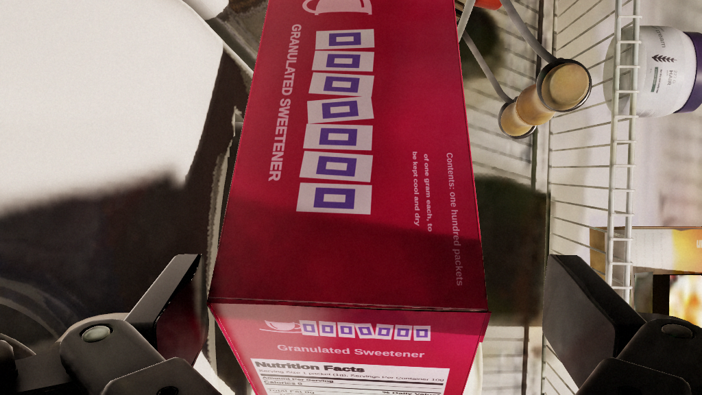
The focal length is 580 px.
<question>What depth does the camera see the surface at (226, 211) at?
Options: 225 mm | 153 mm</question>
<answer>153 mm</answer>
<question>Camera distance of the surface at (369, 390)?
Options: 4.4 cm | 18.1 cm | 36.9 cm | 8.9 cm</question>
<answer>18.1 cm</answer>
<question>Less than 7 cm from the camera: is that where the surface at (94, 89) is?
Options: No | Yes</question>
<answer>No</answer>
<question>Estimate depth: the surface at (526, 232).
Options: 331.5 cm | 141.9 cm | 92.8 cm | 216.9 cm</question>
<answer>92.8 cm</answer>
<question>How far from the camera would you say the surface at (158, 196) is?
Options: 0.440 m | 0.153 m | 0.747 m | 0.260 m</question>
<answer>0.153 m</answer>
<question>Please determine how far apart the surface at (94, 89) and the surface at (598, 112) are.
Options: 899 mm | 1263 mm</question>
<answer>899 mm</answer>
